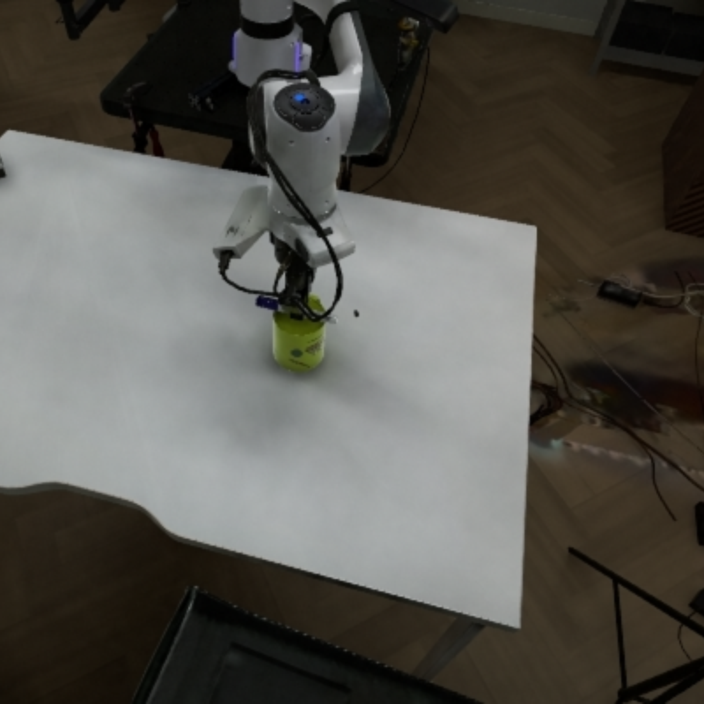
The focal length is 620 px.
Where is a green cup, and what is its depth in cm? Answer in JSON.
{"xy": [289, 338], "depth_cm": 96.0}
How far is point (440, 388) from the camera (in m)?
1.012
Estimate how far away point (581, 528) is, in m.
1.622
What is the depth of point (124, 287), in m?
1.131
